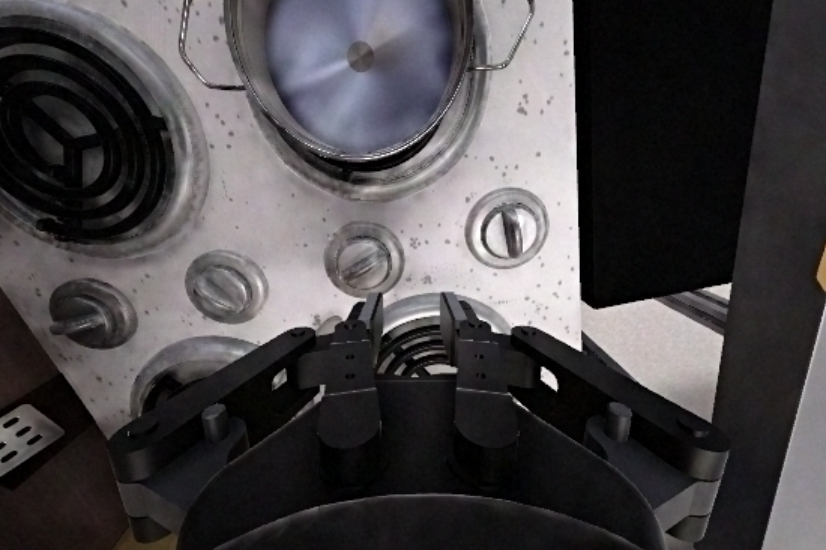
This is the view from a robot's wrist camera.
The span of the dial located at <511, 230> from edge to edge is 3 cm.
